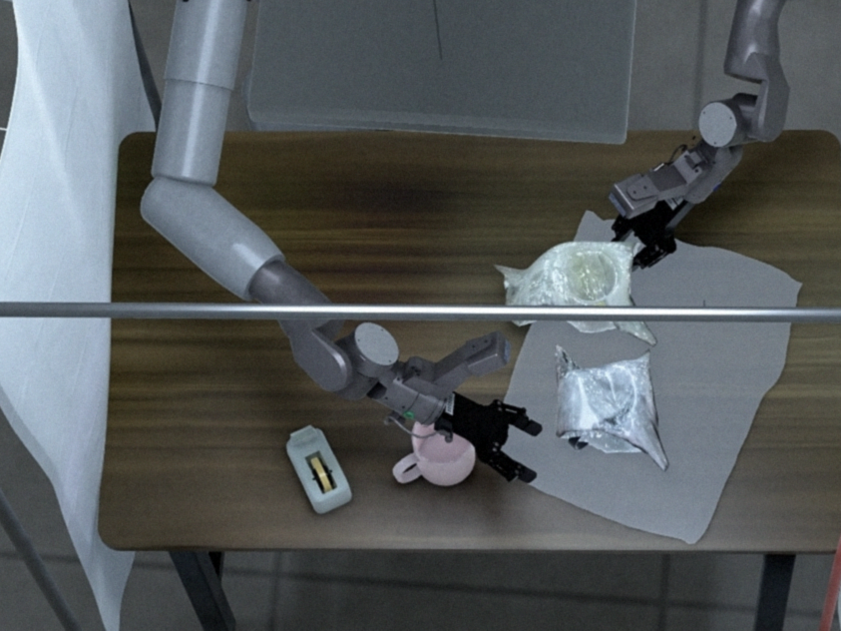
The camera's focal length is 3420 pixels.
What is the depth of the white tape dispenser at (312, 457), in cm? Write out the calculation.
Physical span ~ 11.3 cm
Edges: (299, 430), (336, 507)
Span in the image = sqrt((336 - 299)**2 + (507 - 430)**2) = 85 px
Depth = focal length * physical span / span in the image = 3420 * 11.3 / 85 = 454.7 cm
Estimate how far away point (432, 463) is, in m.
4.479
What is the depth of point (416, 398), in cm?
425.8
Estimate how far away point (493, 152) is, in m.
4.727
